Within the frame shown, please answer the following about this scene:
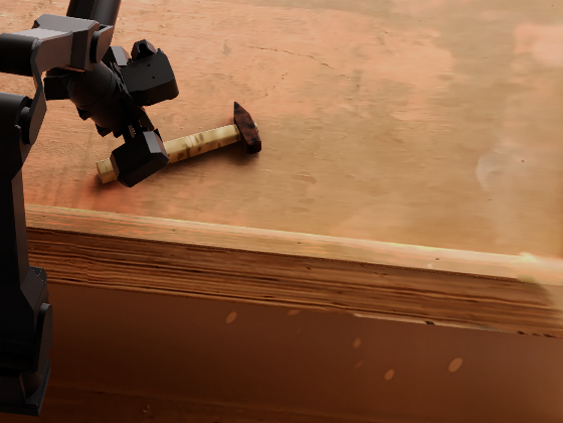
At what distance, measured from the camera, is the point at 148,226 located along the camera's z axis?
2.094 metres

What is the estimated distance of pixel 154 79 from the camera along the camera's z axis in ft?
6.643

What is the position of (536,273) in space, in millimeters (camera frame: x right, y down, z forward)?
(298, 72, 2051)

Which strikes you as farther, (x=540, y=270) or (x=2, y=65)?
(x=540, y=270)

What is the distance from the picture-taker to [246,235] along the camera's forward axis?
2.086m

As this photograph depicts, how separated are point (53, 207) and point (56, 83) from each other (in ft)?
0.705

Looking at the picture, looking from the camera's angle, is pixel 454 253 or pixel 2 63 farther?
pixel 454 253

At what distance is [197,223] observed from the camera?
6.880 feet

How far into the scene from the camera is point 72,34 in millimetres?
1873

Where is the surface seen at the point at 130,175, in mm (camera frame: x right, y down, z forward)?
(-173, -41, 2014)

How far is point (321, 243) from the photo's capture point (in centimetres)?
207.8

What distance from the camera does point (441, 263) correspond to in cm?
206.0

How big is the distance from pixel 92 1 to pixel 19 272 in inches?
13.83

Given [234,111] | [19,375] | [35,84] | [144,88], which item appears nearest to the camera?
[35,84]

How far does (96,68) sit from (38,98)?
0.288 meters

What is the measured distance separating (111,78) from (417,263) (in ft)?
1.367

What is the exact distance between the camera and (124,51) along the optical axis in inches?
83.09
